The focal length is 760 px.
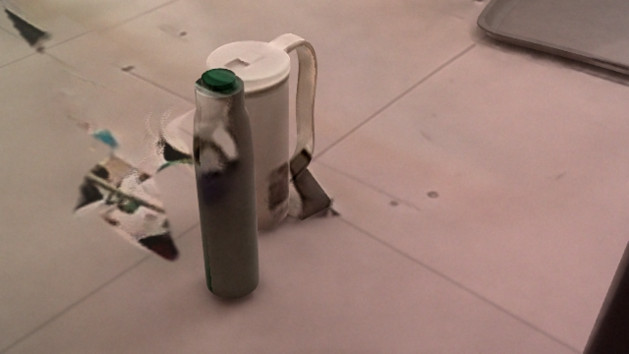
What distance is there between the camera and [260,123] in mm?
946

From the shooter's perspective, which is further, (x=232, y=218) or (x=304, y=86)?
(x=304, y=86)

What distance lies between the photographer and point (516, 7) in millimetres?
1636

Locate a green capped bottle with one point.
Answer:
[223,160]

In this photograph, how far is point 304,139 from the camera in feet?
3.606

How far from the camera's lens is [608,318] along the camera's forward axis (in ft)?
1.151

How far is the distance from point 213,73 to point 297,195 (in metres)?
0.322

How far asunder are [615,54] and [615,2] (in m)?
0.251

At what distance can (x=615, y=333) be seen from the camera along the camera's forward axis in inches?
13.74

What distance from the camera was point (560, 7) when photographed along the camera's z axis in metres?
1.639

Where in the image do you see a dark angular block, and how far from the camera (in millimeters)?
(312, 193), 1084 millimeters

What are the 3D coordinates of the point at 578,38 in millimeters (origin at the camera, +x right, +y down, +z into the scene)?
(526, -275, 1523)

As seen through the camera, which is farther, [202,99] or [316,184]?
[316,184]

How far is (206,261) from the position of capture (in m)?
0.926

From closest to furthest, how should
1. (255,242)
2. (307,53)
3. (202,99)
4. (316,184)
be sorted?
(202,99)
(255,242)
(307,53)
(316,184)

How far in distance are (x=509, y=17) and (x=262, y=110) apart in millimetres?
850

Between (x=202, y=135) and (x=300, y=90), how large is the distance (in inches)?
10.94

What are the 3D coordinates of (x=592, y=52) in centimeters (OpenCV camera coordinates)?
(53.7, -24.1, 147.7)

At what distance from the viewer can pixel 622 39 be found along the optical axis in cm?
152.2
